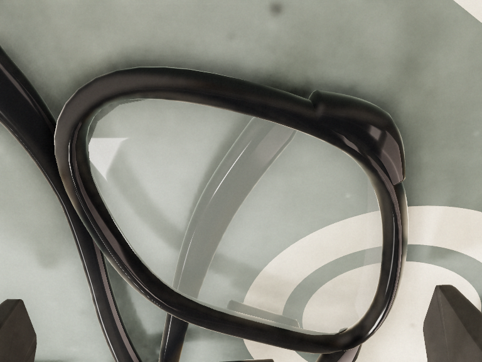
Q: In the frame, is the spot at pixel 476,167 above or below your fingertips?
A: above
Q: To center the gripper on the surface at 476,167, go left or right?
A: right
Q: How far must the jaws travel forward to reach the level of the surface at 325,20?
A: 1.2 cm
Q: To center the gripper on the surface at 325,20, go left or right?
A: right
